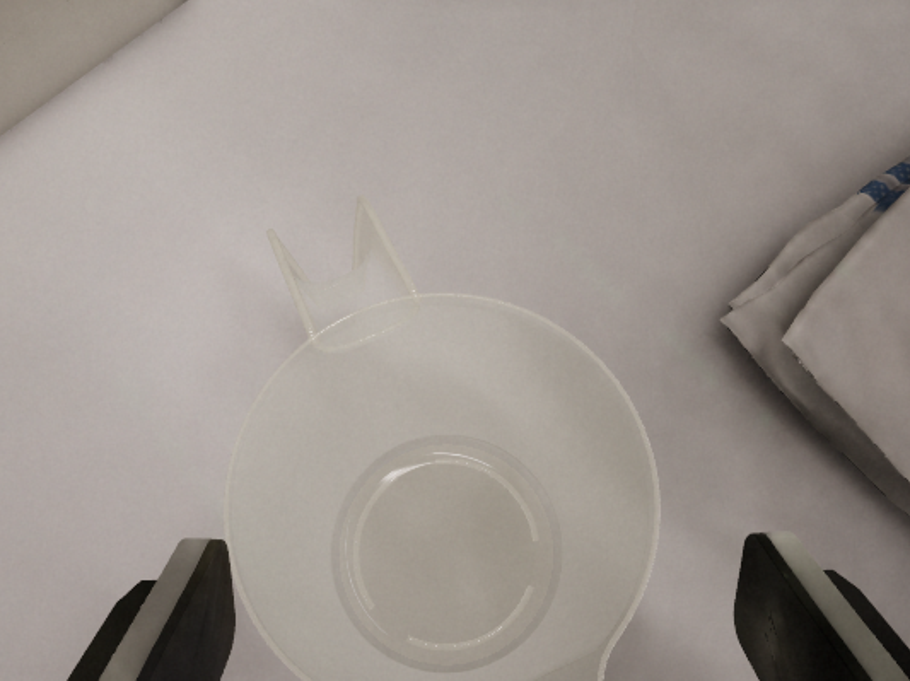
How far are the tips of the gripper jaws from the clear jug? A rough figure will do. Tell me briefly.
About 8 centimetres from the clear jug.

how far is the spot at [449, 62] in front of gripper along the direction its pointing
A rough figure will do. Tell me briefly.
About 20 centimetres.

Tell me whether the hand should shift up or down, as the wrist camera sees it, to point at the spot at [449, 62]. Answer in a sentence.
Move up in the image.

